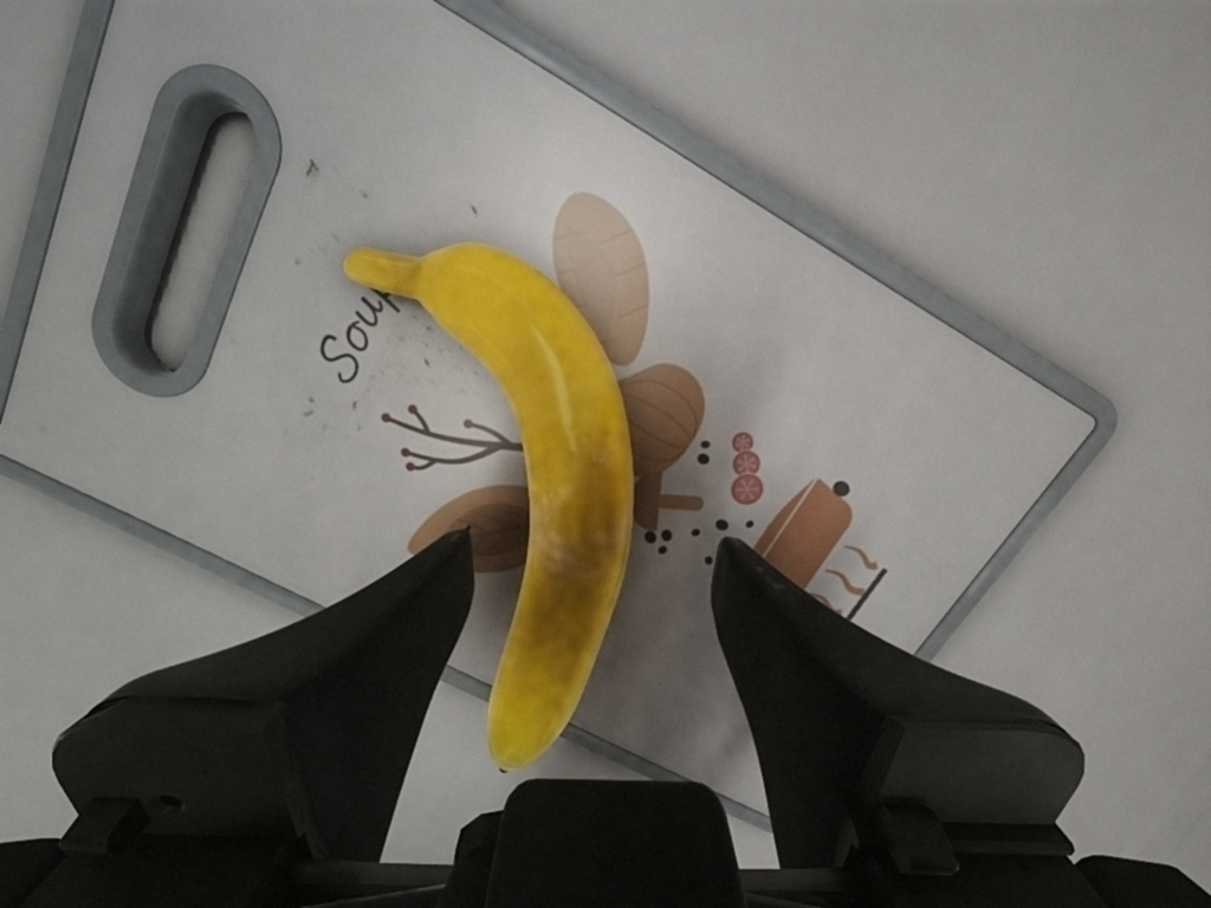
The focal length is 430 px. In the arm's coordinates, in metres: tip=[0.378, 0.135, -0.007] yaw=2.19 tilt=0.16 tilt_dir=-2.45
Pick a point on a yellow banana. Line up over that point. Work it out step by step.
Yellow banana: at (594, 465)
Going straight down, the gripper lands at: (597, 547)
Gap right in the image: about -0.002 m
Gap up in the image: about 0.026 m
Image right, in the arm's axes = (cos(yaw), sin(yaw)) = (cos(2.19), sin(2.19)) = (-0.580, 0.814)
Image up, in the arm's axes = (-sin(yaw), cos(yaw)) = (-0.814, -0.580)
Move = gap right * image right + gap up * image up = -0.002 * (-0.580, 0.814) + 0.026 * (-0.814, -0.580) = (-0.020, -0.017) m
New position = tip + move = (0.378, 0.135) + (-0.020, -0.017) = (0.358, 0.118) m
Distance to move = sqrt((-0.020)^2 + (-0.017)^2) = 0.026 m
Lined up before the move (within 0.02 m)? 0.026 >= 0.02, so no
